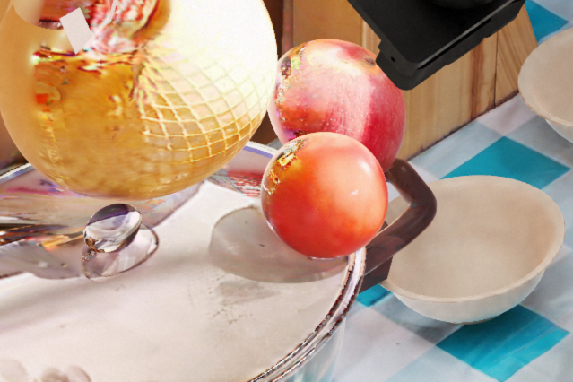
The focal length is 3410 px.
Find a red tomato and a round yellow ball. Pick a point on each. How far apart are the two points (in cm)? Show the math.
Red tomato: pixel (350, 202), depth ≈ 179.2 cm
Round yellow ball: pixel (133, 39), depth ≈ 177.8 cm
Gap in the image plane ≈ 14.2 cm
Depth gap = 179.2 - 177.8 = 1.4 cm
Distance = sqrt(gap in the image plane^2 + depth gap^2) = sqrt(14.2^2 + 1.4^2) = 14.3 cm
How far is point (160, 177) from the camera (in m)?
1.82
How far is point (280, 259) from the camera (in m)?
1.82
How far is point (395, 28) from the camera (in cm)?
141.9
